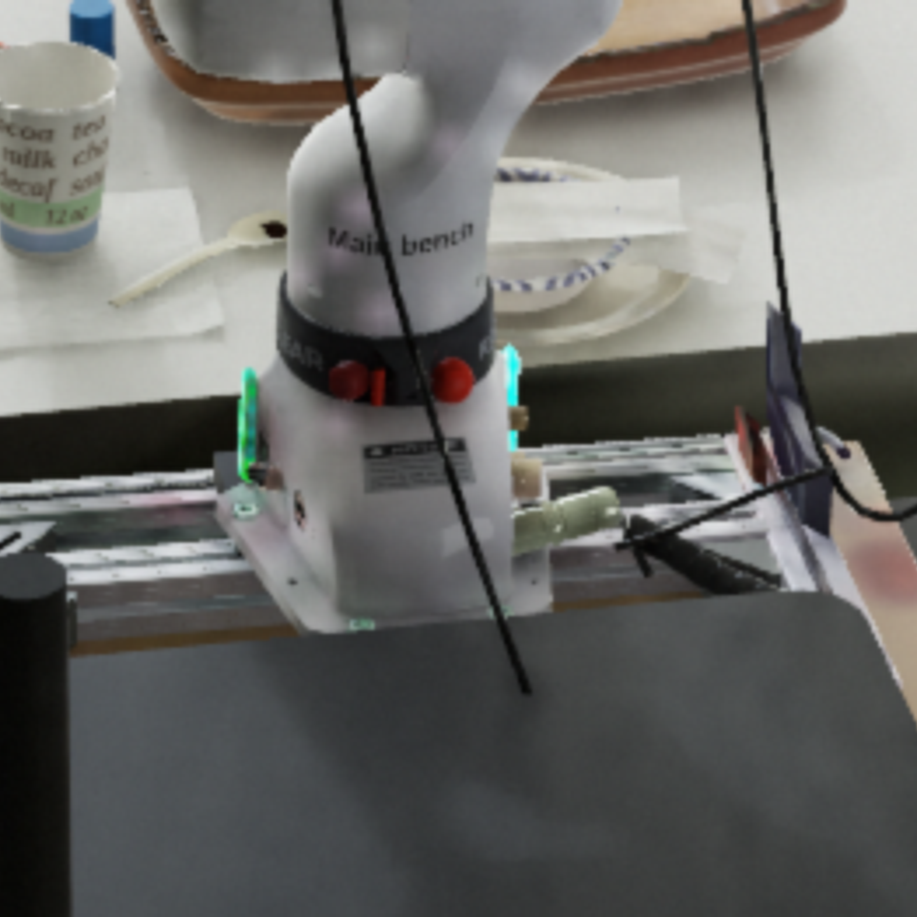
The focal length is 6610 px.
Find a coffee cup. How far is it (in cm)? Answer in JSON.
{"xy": [68, 124], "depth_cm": 397.4}
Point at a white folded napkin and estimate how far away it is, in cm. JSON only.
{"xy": [554, 211], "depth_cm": 403.6}
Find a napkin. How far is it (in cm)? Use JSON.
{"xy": [708, 236], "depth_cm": 404.4}
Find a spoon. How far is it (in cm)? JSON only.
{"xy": [264, 225], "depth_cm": 407.5}
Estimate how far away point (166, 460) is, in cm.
393.6
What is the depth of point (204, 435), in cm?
393.3
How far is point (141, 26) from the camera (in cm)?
419.5
